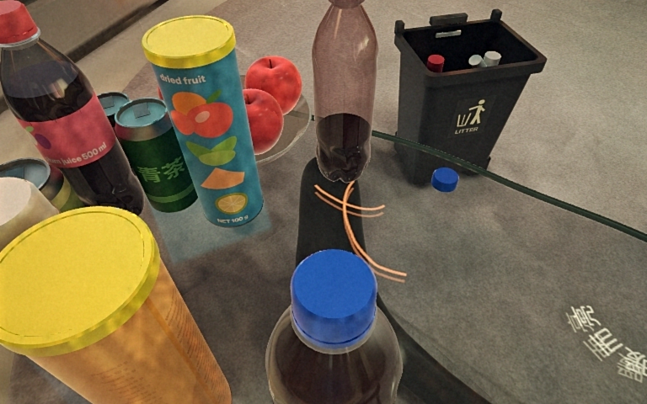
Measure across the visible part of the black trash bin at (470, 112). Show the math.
Real span ~ 26.6 cm
Edges: (400, 54), (518, 99)
Span in the image = sqrt((518 - 400)**2 + (99 - 54)**2) = 126 px
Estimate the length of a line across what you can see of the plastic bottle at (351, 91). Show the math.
Real span ~ 6.2 cm
Edges: (313, 91), (375, 91)
Span in the image = 375 - 313 = 62 px
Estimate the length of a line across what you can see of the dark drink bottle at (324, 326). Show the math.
Real span ~ 5.1 cm
Edges: (274, 326), (392, 326)
Span in the image = 392 - 274 = 118 px
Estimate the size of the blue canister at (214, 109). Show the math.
Real span ~ 20.6 cm
Edges: (180, 16), (254, 218)
Span in the image = sqrt((254 - 180)**2 + (218 - 16)**2) = 215 px
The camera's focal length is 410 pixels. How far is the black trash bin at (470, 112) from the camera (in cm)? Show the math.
Distance = focal length * real span / span in the image = 410 * 26.6 / 126 = 86.6 cm
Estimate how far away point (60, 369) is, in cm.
17.4
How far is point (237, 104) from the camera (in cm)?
35.4
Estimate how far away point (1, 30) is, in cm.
29.3
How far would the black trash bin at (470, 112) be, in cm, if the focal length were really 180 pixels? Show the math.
Distance = focal length * real span / span in the image = 180 * 26.6 / 126 = 38.0 cm
